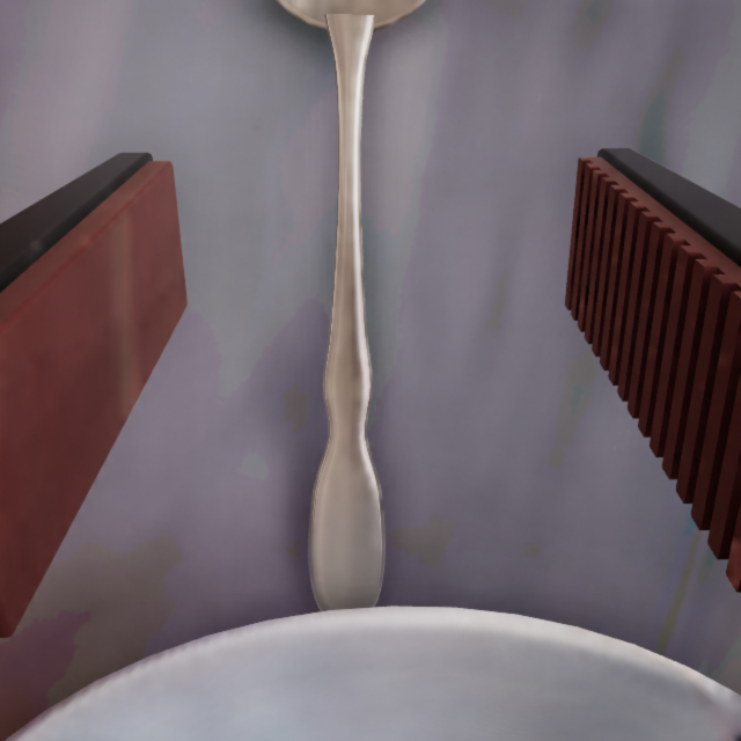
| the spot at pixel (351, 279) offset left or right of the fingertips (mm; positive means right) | -4 |
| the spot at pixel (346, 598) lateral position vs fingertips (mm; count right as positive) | -5 |
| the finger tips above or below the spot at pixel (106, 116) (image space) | below |
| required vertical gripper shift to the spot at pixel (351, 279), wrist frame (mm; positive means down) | 15 |
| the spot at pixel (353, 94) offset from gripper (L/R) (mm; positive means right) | -3 |
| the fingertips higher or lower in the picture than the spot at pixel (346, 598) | higher |
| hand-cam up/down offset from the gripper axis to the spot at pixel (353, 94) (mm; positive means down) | -15 |
